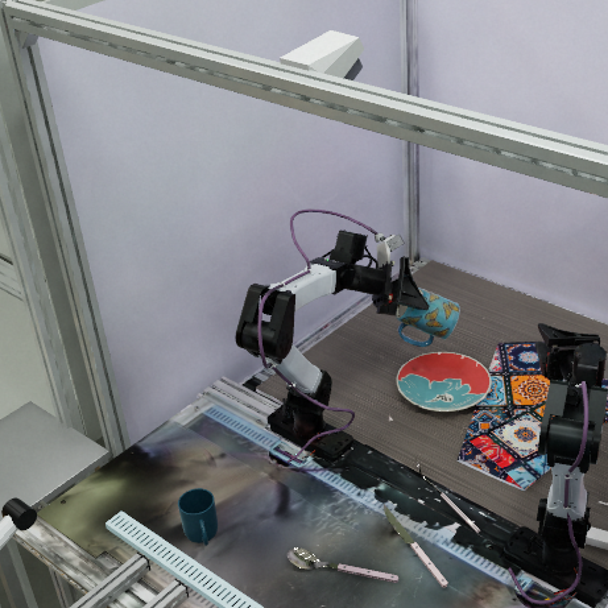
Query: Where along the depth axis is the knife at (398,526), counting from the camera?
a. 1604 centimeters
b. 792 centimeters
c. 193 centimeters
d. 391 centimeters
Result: c.
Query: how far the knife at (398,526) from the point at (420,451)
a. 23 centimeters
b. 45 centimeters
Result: a.
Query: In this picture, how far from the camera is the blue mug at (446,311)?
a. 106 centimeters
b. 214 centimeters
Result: b.
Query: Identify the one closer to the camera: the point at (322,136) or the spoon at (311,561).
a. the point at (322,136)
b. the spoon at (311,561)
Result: b.
